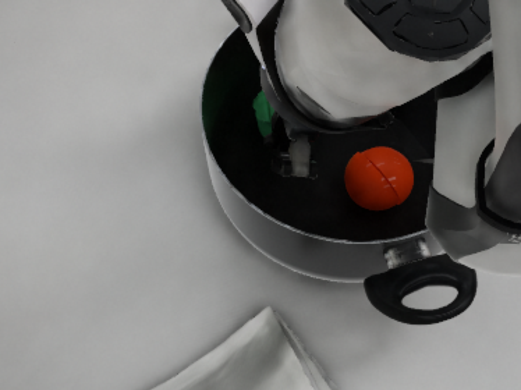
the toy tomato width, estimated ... 58 mm
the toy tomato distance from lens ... 715 mm
